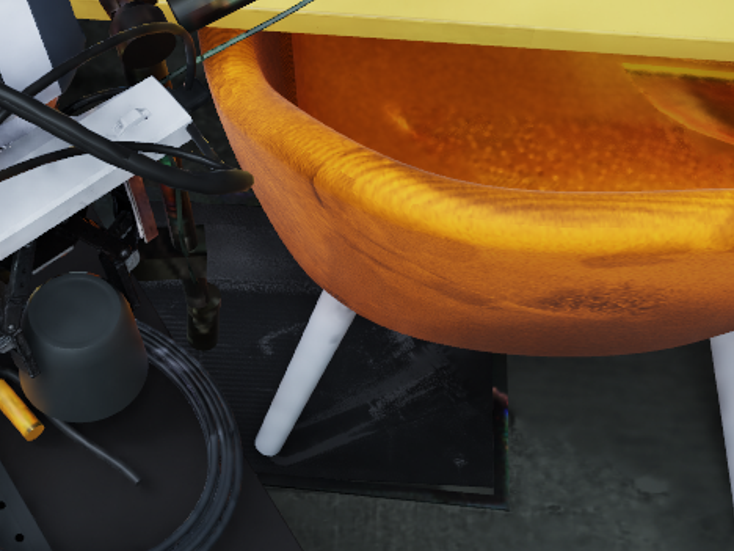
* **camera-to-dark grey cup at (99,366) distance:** 4.4 ft
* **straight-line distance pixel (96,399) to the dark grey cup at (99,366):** 0.1 ft
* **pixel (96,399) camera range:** 4.5 ft
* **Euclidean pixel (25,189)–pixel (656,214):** 1.5 ft
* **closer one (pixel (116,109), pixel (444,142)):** Pixel (116,109)
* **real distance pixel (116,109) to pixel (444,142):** 2.4 ft
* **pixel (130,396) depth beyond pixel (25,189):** 0.6 ft
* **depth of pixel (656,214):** 4.8 ft
